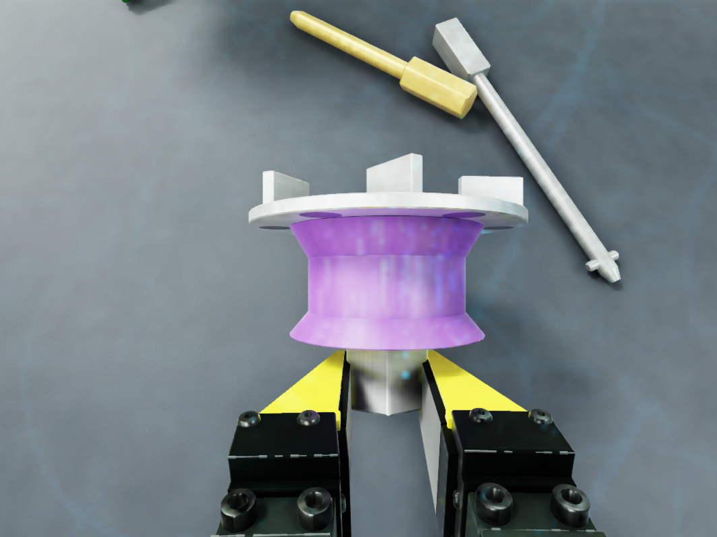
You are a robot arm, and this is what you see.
Input: Depth of the pulley seen at (392, 264) from the viewer, in cm?
Output: Around 9.2 centimetres.
Input: Depth of the grey rod seen at (457, 52) from the viewer, in cm?
Output: Around 19.4 centimetres.
Input: Depth of the bolt seen at (461, 98) from the viewer, in cm?
Output: Around 18.3 centimetres.
